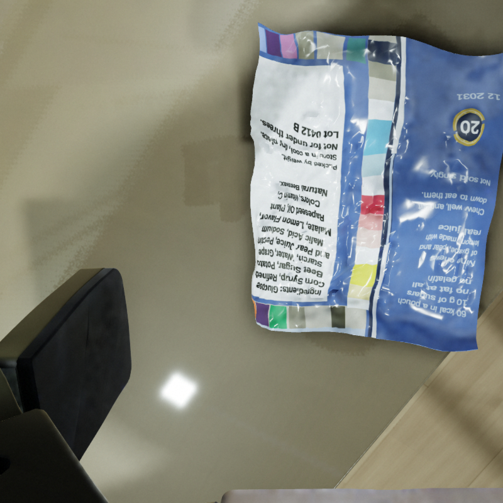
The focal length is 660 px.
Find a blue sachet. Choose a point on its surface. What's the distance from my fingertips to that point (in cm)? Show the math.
Where the fingertips would meet: pixel (362, 300), depth ≈ 13.3 cm
Blue sachet: pixel (326, 213), depth ≈ 16.5 cm
Forward = object depth − fingertip depth = 16.5 − 13.3 = 3.2 cm
Right of the fingertips ≈ -0.8 cm
Down from the fingertips ≈ -2.0 cm
Total distance = √(forward² + right² + down²) = √(3.2² + (-0.8)² + (-2.0)²) = 3.9 cm
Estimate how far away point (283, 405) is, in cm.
19.4
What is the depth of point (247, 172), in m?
0.175
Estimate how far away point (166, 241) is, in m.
0.180
